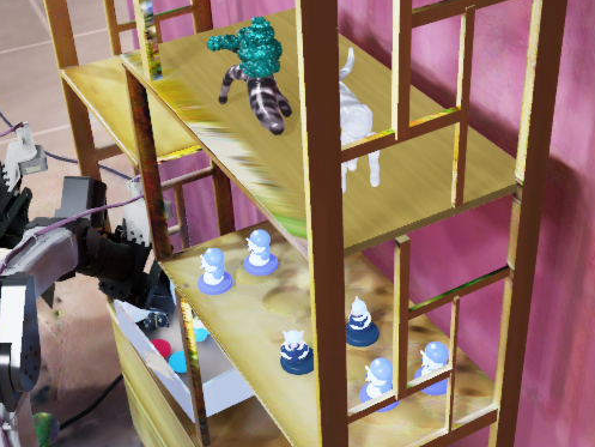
which one closer to camera, the teal figurine located at (254, 59) or the spot at (103, 254)? Answer in a sentence. -> The nearer one is the teal figurine located at (254, 59).
Camera distance of the spot at (18, 218)? Answer in a sentence. -> It's 1.51 m away.
Which one is closer to the lens, the spot at (230, 279) or the spot at (16, 239), in this image? Answer in a sentence. -> I'd say the spot at (230, 279).
Determine whether the spot at (71, 199) is positioned farther from the camera than the spot at (199, 326). -> no
Straight-line distance, the spot at (18, 218) to the teal figurine located at (254, 59)? Answer in a sentence. -> I get 0.66 m.
What's the range from the camera to the spot at (32, 235)? Tell me briefly. -> Close to 1.22 m.
how far away is the spot at (16, 239) from the spot at (230, 279)
Answer in a sentence. -> I get 0.41 m.
What distance separates the spot at (199, 326) from the spot at (103, 254)? Tell me briefly. -> About 0.31 m, straight-line.
